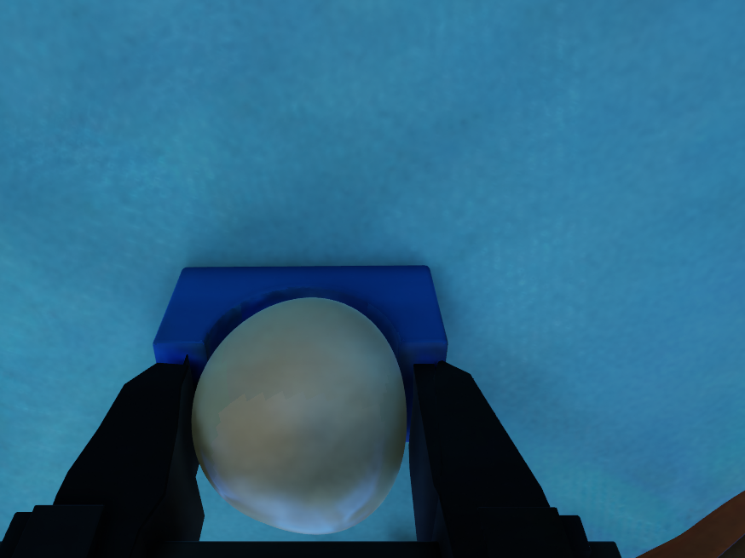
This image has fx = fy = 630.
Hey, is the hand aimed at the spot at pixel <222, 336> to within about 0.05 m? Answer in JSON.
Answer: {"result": true}
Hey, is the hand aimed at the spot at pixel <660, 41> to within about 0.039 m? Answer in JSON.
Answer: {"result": false}
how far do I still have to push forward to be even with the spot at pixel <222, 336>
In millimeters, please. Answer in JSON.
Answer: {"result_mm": 9}
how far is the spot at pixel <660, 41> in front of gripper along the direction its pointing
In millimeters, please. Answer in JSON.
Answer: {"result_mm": 33}
